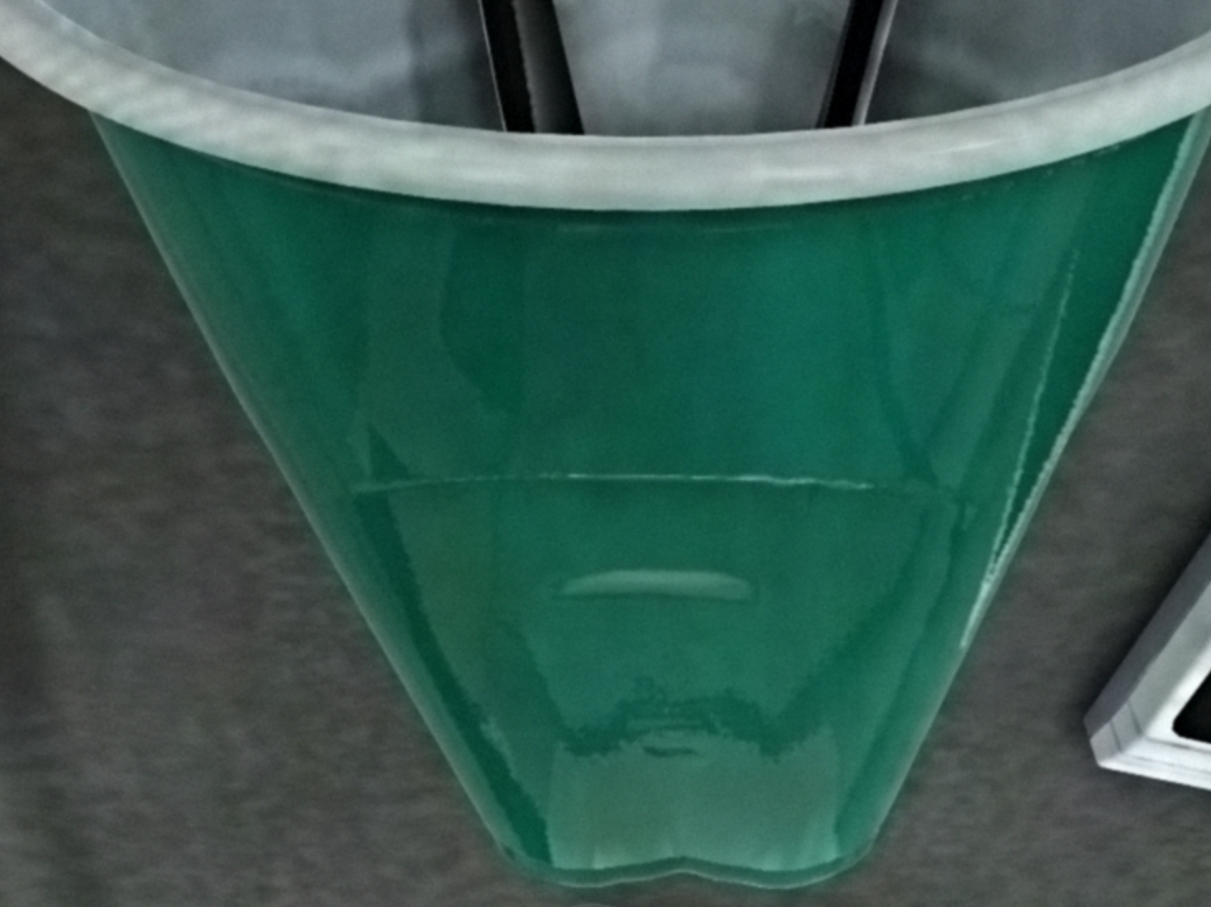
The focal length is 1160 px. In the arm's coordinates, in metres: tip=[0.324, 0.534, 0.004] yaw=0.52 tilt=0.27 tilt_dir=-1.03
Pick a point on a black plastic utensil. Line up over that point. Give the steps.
Black plastic utensil: pixel (541, 104)
Spot straight below the gripper: (819, 697)
Gap right in the picture: about -0.030 m
Gap up in the picture: about 0.036 m
Picture right, in the arm's axes = (cos(yaw), sin(yaw)) = (cos(0.52), sin(0.52)) = (0.868, 0.497)
Picture up, in the arm's axes = (-sin(yaw), cos(yaw)) = (-0.497, 0.868)
Move = gap right * picture right + gap up * picture up = -0.030 * (0.868, 0.497) + 0.036 * (-0.497, 0.868) = (-0.044, 0.016) m
Target = tip + move = (0.324, 0.534) + (-0.044, 0.016) = (0.280, 0.550) m
Length of the move = sqrt((-0.044)^2 + 0.016^2) = 0.047 m
Lined up already (within 0.02 m)? 0.047 >= 0.02, so no
